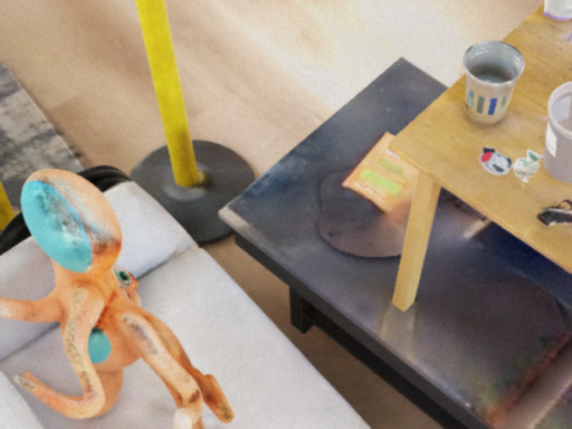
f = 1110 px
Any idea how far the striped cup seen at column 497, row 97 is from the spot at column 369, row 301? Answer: approx. 64 centimeters
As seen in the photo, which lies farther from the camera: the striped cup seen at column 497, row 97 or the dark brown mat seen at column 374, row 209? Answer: the dark brown mat
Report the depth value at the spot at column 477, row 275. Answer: approx. 234 centimeters
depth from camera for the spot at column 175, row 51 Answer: approx. 329 centimeters
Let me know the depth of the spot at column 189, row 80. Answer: approx. 322 centimeters
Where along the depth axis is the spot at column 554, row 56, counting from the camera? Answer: approx. 197 centimeters
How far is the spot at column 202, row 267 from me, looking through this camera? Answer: approx. 243 centimeters
